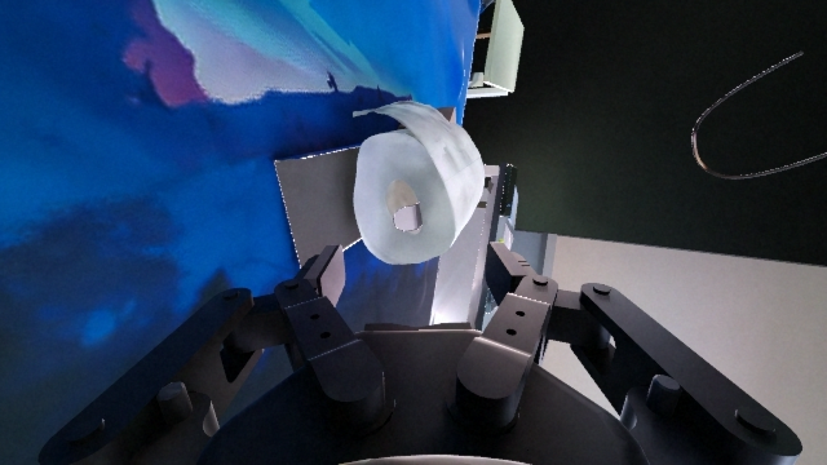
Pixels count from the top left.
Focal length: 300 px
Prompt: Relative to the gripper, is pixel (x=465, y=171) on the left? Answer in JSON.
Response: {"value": false}

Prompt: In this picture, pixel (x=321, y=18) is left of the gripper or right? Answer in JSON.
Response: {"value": "left"}

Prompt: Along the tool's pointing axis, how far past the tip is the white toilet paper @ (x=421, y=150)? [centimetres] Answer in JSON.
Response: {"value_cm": 9.0}

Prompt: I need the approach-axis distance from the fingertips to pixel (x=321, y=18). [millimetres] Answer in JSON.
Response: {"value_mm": 134}

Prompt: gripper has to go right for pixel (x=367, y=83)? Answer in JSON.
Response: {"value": false}

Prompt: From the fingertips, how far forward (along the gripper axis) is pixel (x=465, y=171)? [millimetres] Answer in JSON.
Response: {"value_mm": 129}

